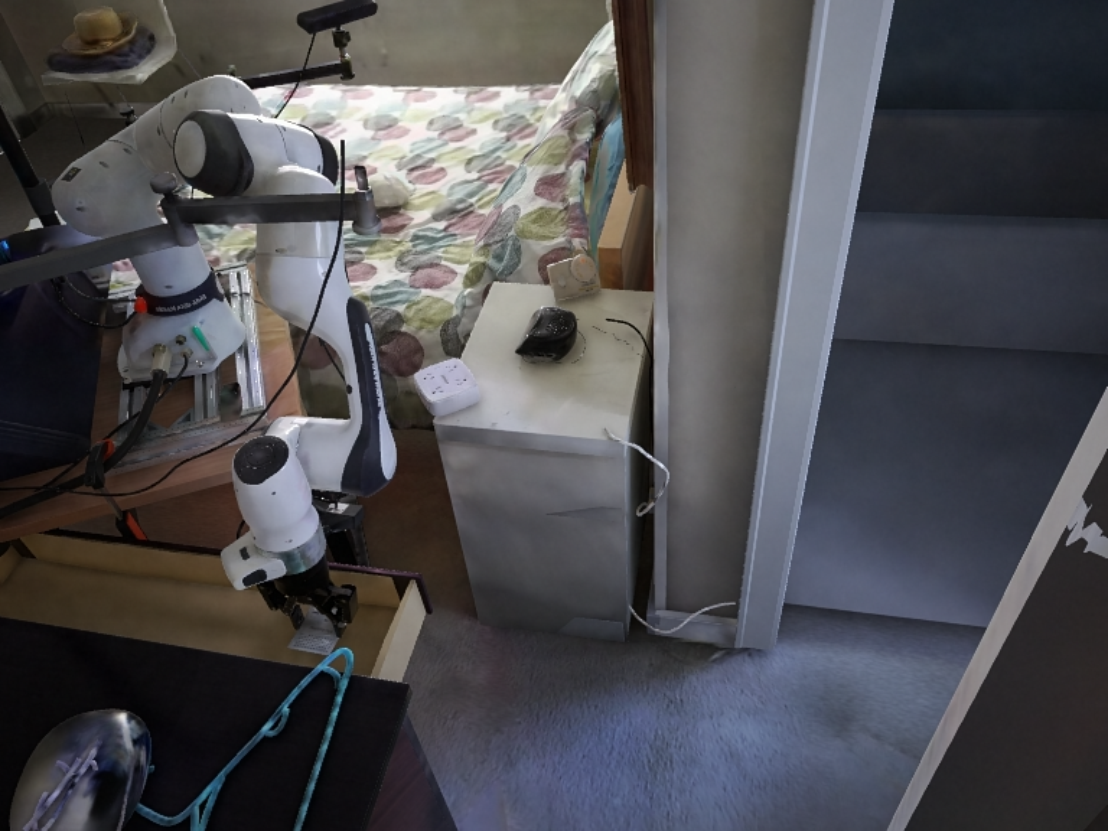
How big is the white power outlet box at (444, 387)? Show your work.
Real span ≈ 10.7 cm
Edge pixels: (419, 398), (473, 376)
Span in pixels = √((473 − 419)² + (398 − 376)²) = 58 px
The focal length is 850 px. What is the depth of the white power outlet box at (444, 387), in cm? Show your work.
Distance = focal length × real span / span in pixels = 850 × 10.7 / 58 = 156.8 cm
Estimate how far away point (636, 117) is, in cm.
122.6
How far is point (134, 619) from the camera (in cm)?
134.2
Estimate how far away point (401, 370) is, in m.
2.232
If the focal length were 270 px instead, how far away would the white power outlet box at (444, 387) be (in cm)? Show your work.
Distance = focal length × real span / span in pixels = 270 × 10.7 / 58 = 49.8 cm
